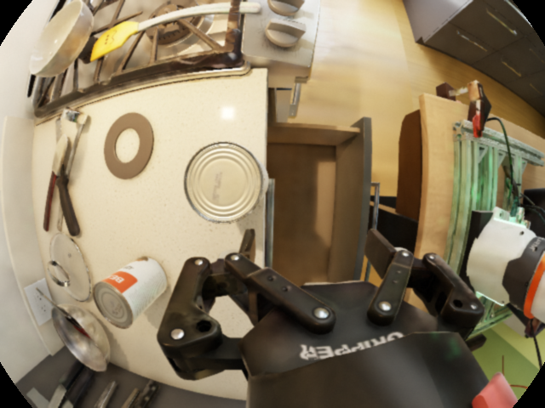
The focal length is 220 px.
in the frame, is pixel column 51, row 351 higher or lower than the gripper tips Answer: lower
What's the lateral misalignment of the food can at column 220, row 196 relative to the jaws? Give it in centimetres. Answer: left: 7.8
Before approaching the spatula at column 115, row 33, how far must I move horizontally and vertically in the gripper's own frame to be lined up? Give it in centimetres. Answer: left: 30.5, then up: 28.7
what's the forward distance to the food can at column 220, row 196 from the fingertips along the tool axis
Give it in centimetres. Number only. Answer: 3.3
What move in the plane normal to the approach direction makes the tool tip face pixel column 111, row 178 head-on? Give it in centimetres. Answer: left: 31.5, then up: 2.1
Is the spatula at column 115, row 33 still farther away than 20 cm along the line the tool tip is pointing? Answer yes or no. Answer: no
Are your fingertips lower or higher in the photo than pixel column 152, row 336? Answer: higher
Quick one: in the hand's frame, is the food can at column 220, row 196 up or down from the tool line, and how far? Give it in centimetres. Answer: up: 2.0
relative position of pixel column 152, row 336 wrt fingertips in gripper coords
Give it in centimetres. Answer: left: 28.1, then down: 29.5, then forward: 8.4
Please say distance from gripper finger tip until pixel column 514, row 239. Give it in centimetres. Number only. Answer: 36.1
